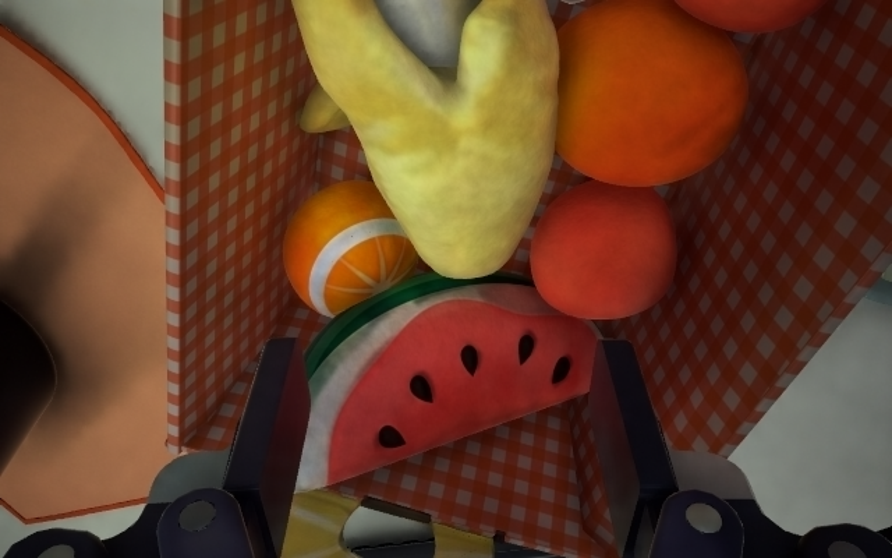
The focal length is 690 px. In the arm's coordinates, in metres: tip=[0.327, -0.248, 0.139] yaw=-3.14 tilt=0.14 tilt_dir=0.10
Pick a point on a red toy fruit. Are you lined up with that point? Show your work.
Red toy fruit: at (584, 254)
Where the gripper would land: (480, 191)
Offset right in the image: about 0.034 m
Offset up in the image: about -0.028 m
Image right, in the arm's axes = (cos(yaw), sin(yaw)) = (cos(-3.14), sin(-3.14)) = (-1.000, -0.002)
Image up, in the arm's axes = (-sin(yaw), cos(yaw)) = (0.002, -1.000)
Move = offset right * image right + offset up * image up = 0.034 * (-1.000, -0.002) + (-0.028) * (0.002, -1.000) = (-0.034, 0.028) m
Target = tip + move = (0.327, -0.248) + (-0.034, 0.028) = (0.293, -0.220) m
Distance to move = sqrt((-0.034)^2 + 0.028^2) = 0.044 m
Lined up (within 0.02 m)? 0.044 >= 0.02, so no
